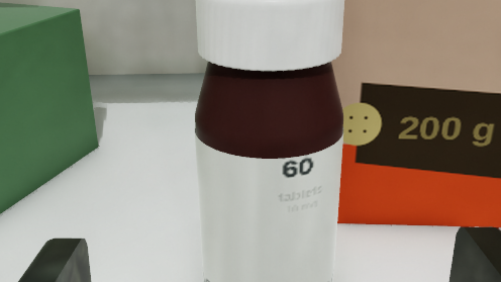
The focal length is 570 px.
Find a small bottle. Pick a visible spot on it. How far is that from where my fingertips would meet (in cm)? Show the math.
Where the fingertips would meet: pixel (269, 261), depth ~ 11.9 cm
Small bottle: pixel (265, 186), depth ~ 17.4 cm
Ahead = object depth - fingertip depth = 17.4 - 11.9 = 5.5 cm
Right of the fingertips ~ 0.0 cm
Down from the fingertips ~ -1.3 cm
Total distance = sqrt(ahead**2 + right**2 + down**2) = sqrt(5.5**2 + 0.0**2 + (-1.3)**2) = 5.7 cm
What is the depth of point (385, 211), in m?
0.25
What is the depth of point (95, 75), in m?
0.46
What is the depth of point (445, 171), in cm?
24.3
